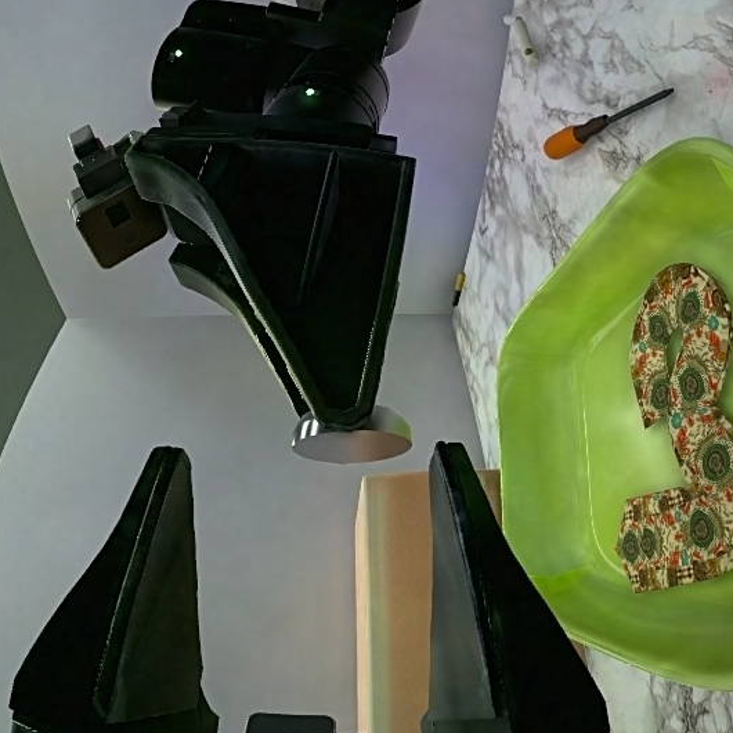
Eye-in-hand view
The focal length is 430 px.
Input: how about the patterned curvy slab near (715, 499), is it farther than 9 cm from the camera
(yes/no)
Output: Yes.
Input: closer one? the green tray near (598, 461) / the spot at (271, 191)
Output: The spot at (271, 191).
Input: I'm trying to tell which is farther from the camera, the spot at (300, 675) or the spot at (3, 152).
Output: The spot at (3, 152).
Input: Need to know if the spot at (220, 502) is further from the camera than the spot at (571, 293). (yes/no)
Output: Yes.
